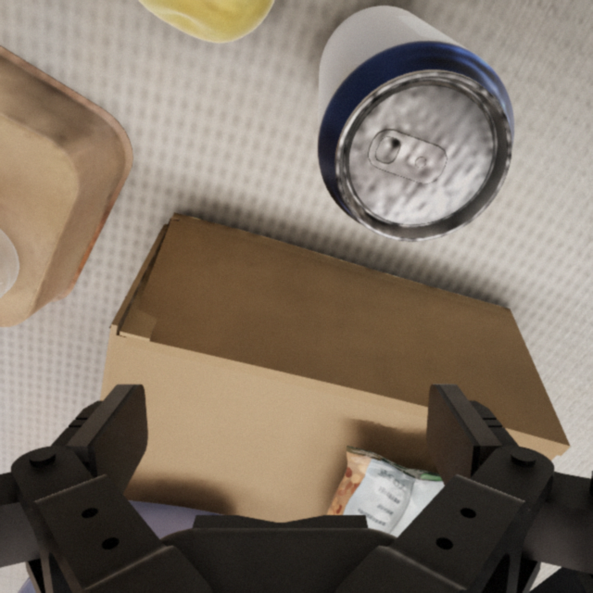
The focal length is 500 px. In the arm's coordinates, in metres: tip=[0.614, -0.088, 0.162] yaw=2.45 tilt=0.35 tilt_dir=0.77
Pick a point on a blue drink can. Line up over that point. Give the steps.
Blue drink can: pixel (447, 132)
Where the gripper would land: (304, 174)
Offset right in the image ≈ 0.047 m
Offset up in the image ≈ 0.072 m
Image right, in the arm's axes = (cos(yaw), sin(yaw)) = (cos(2.45), sin(2.45)) = (-0.770, 0.638)
Image up, in the arm's axes = (-sin(yaw), cos(yaw)) = (-0.638, -0.770)
Move = offset right × image right + offset up × image up = 0.047 × (-0.770, 0.638) + 0.072 × (-0.638, -0.770) = (-0.082, -0.025) m
Target = tip + move = (0.614, -0.088) + (-0.082, -0.025) = (0.532, -0.113) m
Length of the move = √((-0.082)² + (-0.025)²) = 0.086 m
Lined up to begin with (within 0.02 m)? 0.086 ≥ 0.02, so no
